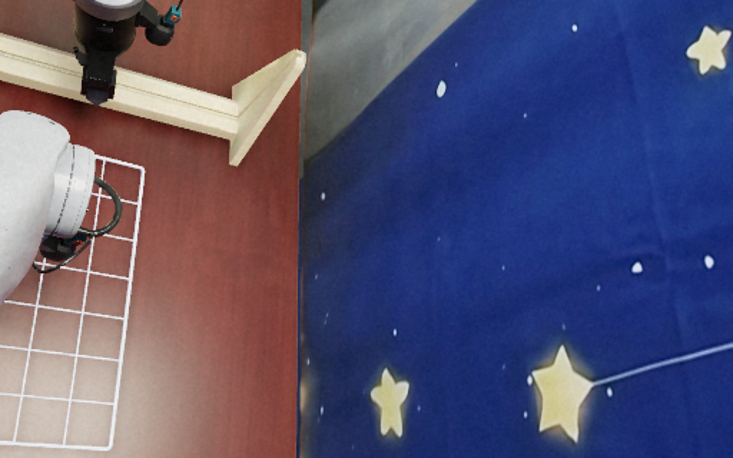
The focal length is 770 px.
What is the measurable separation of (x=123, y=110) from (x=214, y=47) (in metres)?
0.187

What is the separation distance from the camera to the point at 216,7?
113.7cm

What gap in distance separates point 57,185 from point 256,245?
461mm

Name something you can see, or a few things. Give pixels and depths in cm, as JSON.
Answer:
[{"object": "light wooden stand", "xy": [258, 90], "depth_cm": 101.7}]

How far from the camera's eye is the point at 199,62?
1.088 metres

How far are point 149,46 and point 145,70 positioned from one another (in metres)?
0.040

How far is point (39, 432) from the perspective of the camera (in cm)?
81.5

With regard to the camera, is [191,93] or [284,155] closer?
[191,93]

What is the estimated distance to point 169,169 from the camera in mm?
1005

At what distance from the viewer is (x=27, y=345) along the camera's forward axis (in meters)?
0.838

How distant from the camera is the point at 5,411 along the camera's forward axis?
804mm

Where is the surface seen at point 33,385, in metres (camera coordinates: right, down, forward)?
(-0.360, 0.169, 0.828)

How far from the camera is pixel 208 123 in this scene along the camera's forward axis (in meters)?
1.035

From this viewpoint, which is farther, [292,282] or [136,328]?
[292,282]

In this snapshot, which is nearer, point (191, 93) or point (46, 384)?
point (46, 384)

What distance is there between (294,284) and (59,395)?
1.104 feet

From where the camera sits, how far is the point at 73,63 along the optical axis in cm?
95.5

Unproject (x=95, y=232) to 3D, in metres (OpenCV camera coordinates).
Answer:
(-0.253, 0.003, 0.714)
